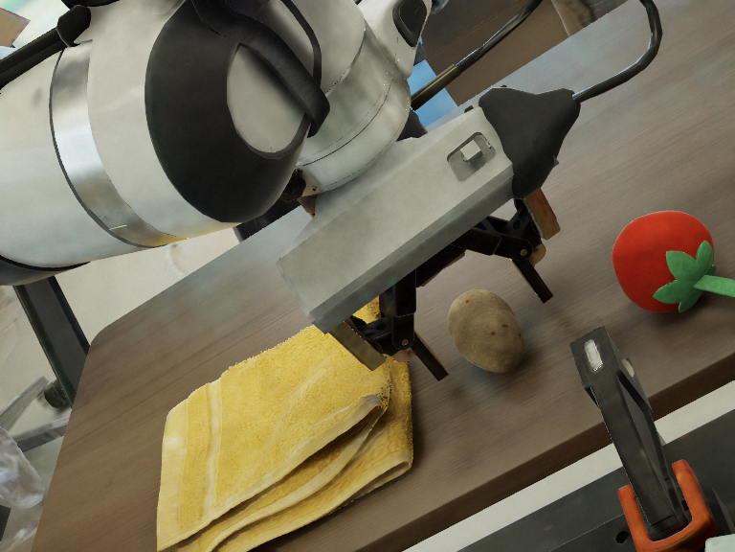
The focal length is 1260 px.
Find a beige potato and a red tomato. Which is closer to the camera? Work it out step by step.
Beige potato: pixel (490, 326), depth ≈ 70.9 cm
Red tomato: pixel (678, 262), depth ≈ 64.4 cm
Depths: 64.4 < 70.9
Closer: red tomato
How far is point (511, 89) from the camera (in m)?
0.570
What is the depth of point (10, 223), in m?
0.519
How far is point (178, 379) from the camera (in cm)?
97.5
